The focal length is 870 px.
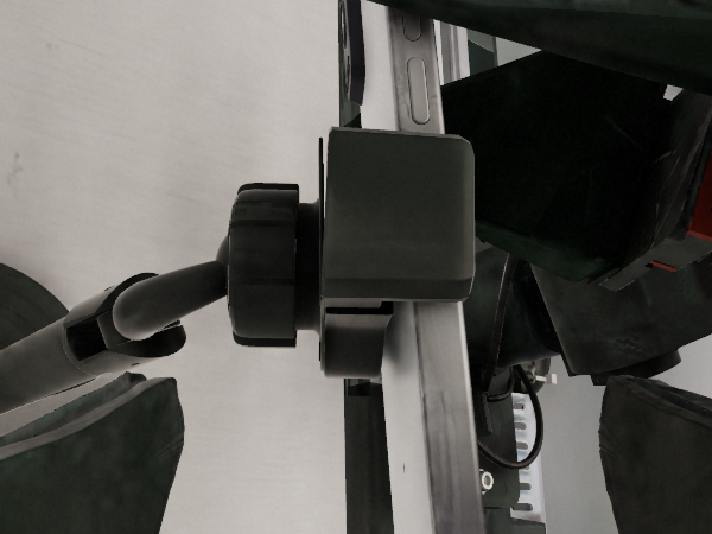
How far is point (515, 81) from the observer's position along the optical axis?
0.233 meters

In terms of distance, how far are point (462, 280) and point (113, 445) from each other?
53 millimetres

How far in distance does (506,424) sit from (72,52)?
0.934 feet

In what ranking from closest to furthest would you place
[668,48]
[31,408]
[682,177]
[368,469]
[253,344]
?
[31,408], [668,48], [253,344], [682,177], [368,469]

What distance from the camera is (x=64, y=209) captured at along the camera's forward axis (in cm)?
35.9

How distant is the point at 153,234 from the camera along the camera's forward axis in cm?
38.3

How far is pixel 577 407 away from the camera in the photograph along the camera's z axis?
1.828ft

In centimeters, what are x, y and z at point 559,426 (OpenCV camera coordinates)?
(12.6, 9.9, 54.0)

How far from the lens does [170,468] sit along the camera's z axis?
127 millimetres

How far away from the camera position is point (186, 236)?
395 mm

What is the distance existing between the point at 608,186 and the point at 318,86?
0.902 feet

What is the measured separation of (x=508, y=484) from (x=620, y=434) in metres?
0.354

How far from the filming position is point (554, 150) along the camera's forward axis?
0.229m

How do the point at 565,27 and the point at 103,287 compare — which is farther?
the point at 103,287

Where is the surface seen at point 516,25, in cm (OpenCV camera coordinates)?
(2.4, -3.6, 13.0)

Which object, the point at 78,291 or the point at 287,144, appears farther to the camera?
the point at 287,144

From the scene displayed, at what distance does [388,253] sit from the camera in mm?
125
